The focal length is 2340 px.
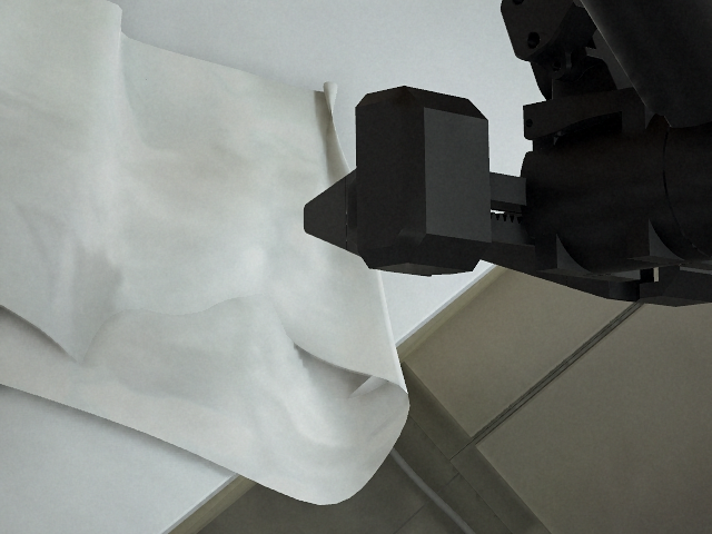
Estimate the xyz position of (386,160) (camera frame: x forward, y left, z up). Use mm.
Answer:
(800, -10, 36)

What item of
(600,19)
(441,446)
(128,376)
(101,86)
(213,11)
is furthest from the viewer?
(441,446)

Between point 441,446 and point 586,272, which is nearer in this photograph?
point 586,272

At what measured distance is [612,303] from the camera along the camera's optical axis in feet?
7.475

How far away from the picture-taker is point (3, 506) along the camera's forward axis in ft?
2.876

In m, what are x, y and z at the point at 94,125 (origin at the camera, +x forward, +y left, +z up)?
(1.005, 0.112, 0.061)

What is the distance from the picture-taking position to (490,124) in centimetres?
123.6

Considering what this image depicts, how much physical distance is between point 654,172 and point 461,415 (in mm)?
1620

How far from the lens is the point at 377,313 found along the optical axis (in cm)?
103.3

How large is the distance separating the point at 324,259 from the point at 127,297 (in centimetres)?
11.4

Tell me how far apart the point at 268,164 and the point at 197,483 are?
18.3 cm

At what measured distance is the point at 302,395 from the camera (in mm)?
1014

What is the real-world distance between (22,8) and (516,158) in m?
0.315

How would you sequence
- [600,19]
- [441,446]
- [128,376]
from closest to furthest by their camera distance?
1. [600,19]
2. [128,376]
3. [441,446]

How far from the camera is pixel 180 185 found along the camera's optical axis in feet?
3.362

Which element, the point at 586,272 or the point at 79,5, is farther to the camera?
the point at 79,5

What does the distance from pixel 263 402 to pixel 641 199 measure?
0.808 feet

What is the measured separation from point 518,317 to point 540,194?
59.22 inches

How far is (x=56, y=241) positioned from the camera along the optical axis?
0.950m

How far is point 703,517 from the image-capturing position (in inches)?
91.14

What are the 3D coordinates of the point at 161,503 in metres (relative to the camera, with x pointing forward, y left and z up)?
(0.928, 0.077, -0.094)

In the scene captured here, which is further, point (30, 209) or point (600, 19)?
point (30, 209)

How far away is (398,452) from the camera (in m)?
2.415
